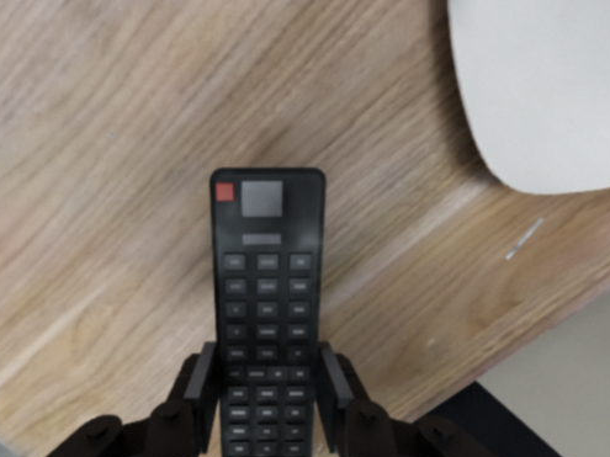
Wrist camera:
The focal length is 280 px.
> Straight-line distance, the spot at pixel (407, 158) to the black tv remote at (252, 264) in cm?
11.7 cm
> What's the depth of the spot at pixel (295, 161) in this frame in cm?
16.2 cm
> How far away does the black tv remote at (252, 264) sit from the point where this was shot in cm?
9.8 cm
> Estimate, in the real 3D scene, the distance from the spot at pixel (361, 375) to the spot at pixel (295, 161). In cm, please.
14.7 cm
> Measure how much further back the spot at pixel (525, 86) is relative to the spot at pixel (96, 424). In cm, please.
10.7 cm
